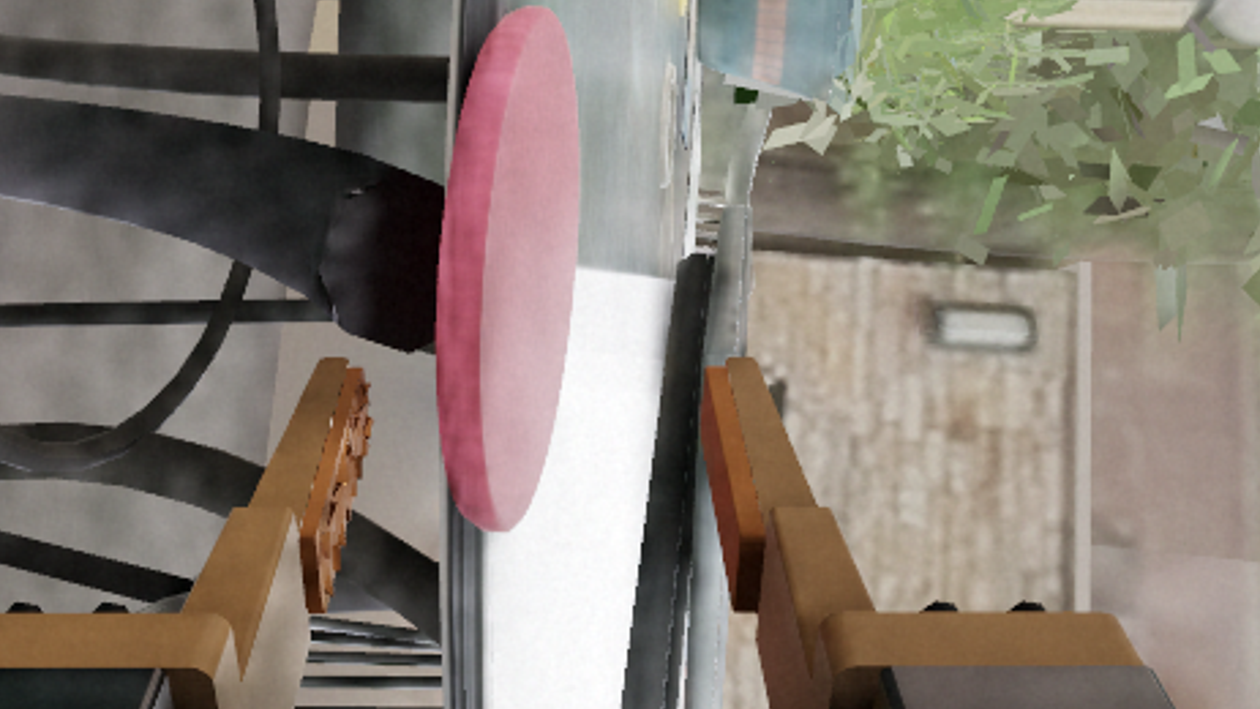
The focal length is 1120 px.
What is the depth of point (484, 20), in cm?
17.5
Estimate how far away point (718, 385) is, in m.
0.15
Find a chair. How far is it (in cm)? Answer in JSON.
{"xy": [173, 593], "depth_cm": 73.9}
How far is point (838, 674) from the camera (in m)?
0.10
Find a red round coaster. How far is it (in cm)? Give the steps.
Position in the image: (514, 421)
Edge pixels: (487, 531), (527, 5)
Apparent size = sqrt((527 - 487)**2 + (531 - 5)**2) = 528 px
Physical size ~ 8.1 cm
Depth = focal length * physical size / apparent size = 1120 * 8.1 / 528 = 17.2 cm
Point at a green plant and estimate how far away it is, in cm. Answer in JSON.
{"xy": [830, 36], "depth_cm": 77.6}
